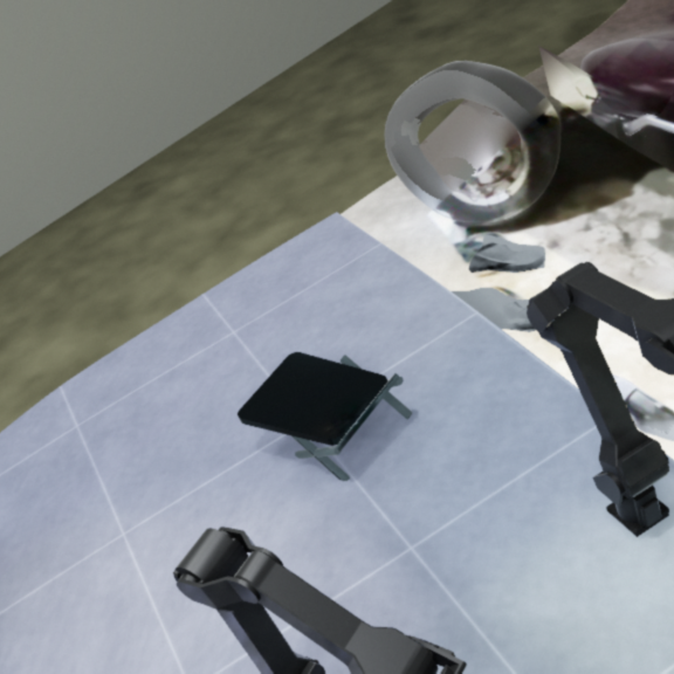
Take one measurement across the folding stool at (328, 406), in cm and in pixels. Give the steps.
True size ≈ 20.2 cm
Edges: (297, 457), (355, 363)
Size in the image = √((355 - 297)² + (457 - 363)²) = 110 px
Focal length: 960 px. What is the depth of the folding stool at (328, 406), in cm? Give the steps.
Depth = focal length · true size / size in the image = 960 · 20.2 / 110 = 176.3 cm
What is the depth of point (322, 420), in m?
1.664
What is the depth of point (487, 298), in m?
2.169
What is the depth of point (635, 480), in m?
1.295
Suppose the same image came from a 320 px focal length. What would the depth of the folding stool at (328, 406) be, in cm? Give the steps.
Depth = focal length · true size / size in the image = 320 · 20.2 / 110 = 58.8 cm
